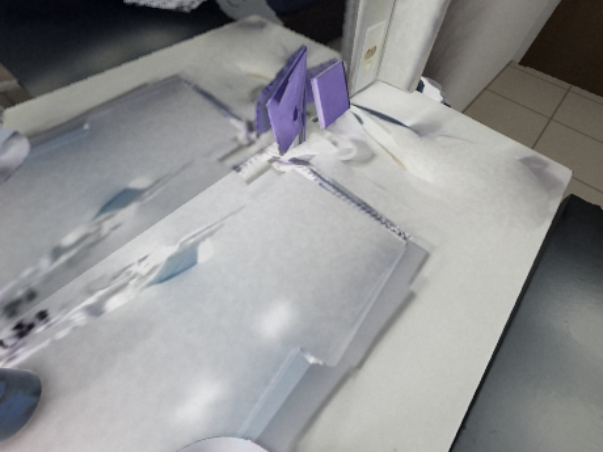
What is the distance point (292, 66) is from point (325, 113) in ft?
0.315

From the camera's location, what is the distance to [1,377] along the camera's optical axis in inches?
9.46

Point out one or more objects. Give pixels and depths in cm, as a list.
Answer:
- purple folded paper (290, 97): 35.2 cm

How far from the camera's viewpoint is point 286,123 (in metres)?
0.372

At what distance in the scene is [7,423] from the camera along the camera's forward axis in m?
0.243

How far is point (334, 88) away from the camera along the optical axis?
402 millimetres

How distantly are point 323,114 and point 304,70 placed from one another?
76mm

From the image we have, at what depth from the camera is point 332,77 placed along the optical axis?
1.276 feet

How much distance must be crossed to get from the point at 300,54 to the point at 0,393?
415mm

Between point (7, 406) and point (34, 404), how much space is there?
26 millimetres

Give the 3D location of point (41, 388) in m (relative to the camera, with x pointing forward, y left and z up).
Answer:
(0.270, 0.218, -0.132)

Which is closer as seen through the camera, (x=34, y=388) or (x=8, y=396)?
(x=8, y=396)

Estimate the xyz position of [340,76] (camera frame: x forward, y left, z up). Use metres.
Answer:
(0.401, -0.064, 0.238)

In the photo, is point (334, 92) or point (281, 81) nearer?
point (281, 81)

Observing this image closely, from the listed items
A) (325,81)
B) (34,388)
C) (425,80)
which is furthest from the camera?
(425,80)

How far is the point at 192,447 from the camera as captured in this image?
0.249 meters

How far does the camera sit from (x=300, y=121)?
387mm

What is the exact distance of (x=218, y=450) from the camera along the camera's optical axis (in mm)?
248
